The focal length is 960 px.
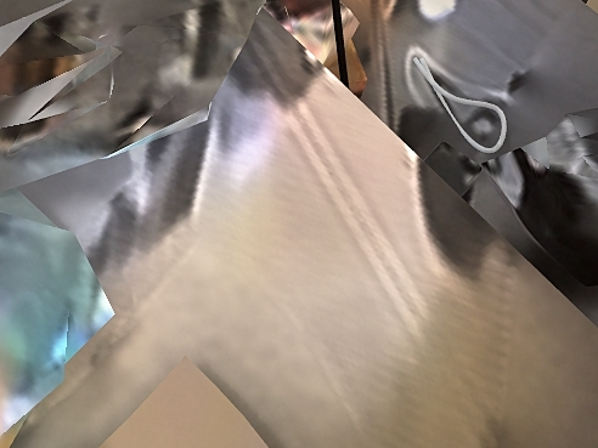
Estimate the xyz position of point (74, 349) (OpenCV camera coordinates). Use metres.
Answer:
(-0.087, 0.049, 0.373)

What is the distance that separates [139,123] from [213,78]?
50mm

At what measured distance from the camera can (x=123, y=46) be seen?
442 mm

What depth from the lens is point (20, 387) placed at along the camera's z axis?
0.351 meters

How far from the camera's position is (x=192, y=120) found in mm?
456

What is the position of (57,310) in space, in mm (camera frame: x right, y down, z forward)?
(-93, 33, 370)

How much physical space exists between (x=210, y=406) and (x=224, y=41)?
183 millimetres

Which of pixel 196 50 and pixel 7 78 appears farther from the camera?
pixel 196 50

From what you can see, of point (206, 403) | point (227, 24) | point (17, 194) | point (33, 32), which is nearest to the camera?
point (206, 403)

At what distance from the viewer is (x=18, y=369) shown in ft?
1.159

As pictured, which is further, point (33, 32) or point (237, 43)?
point (237, 43)

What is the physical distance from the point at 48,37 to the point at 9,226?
10.4cm

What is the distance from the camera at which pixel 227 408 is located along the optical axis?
1.230 ft

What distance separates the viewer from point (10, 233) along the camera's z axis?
1.242 feet

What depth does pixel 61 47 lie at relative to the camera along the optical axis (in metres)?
0.437

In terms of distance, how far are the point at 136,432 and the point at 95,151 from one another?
0.124m

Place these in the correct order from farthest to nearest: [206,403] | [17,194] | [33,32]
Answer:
1. [33,32]
2. [17,194]
3. [206,403]

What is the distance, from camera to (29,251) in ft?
1.242

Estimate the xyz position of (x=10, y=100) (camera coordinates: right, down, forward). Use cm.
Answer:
(-12.7, -5.4, 41.7)

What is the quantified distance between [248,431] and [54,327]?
0.277 ft

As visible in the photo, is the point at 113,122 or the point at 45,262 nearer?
the point at 45,262

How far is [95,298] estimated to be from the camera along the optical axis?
0.384 metres
